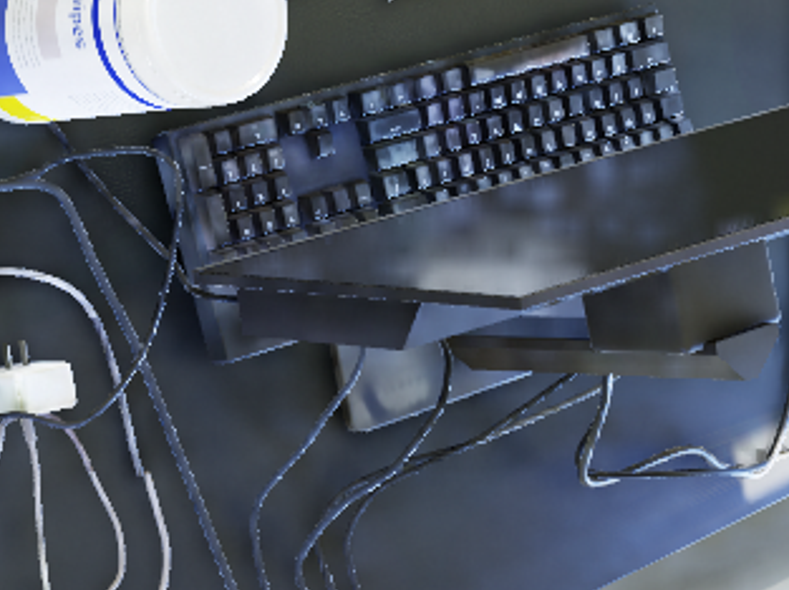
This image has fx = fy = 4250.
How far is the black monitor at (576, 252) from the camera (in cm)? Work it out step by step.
Real span ≈ 14.3 cm
Edges: (553, 169), (610, 375)
Span in the image = √((610 - 553)² + (375 - 169)²) = 214 px
Depth = focal length × real span / span in the image = 4250 × 14.3 / 214 = 284.0 cm
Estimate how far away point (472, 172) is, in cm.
286.0
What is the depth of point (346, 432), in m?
2.83
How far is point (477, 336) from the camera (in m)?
2.84
